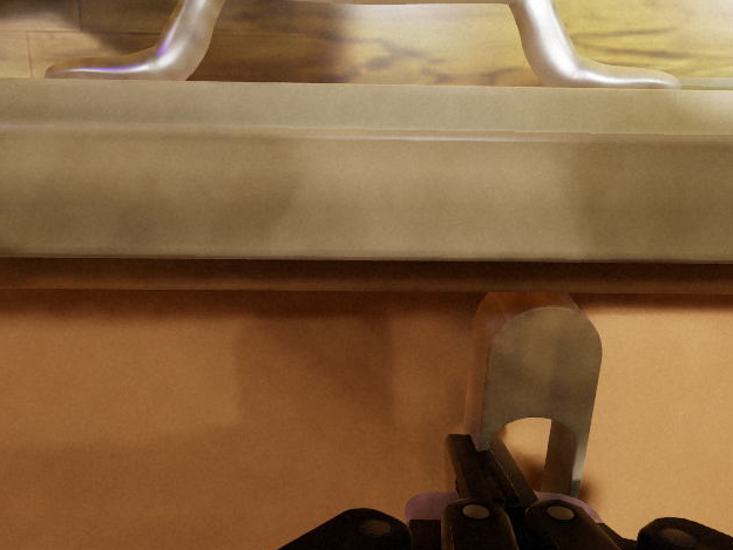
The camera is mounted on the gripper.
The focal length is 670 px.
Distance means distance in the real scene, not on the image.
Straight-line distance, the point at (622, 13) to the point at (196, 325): 0.844 meters.
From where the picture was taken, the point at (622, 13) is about 0.863 meters away.
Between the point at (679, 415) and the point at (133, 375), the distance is 0.166 meters.
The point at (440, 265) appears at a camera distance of 0.105 meters.
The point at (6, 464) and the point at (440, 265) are 0.167 meters apart.
